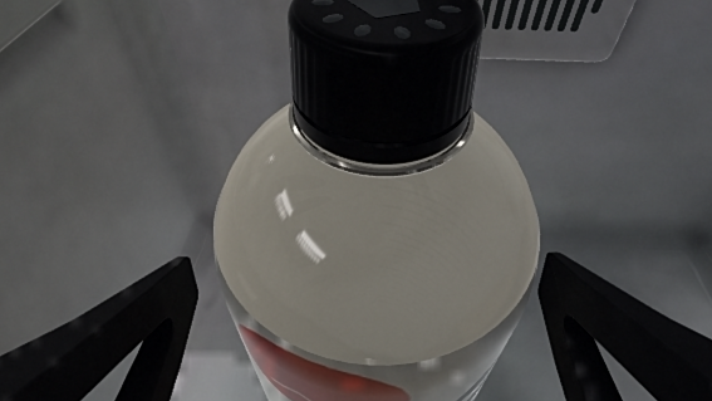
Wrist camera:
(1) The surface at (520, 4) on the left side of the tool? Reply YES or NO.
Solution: NO.
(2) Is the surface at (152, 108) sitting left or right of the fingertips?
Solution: Left.
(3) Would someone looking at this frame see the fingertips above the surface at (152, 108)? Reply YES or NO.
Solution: NO.
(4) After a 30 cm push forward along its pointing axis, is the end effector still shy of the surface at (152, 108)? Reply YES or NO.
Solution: NO.
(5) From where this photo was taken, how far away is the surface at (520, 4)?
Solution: 18.9 cm.
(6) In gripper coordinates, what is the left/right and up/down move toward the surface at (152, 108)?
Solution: Left: 11.6 cm and down: 1.1 cm.
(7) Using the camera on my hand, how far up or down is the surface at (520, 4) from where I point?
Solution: Up: 4.6 cm.
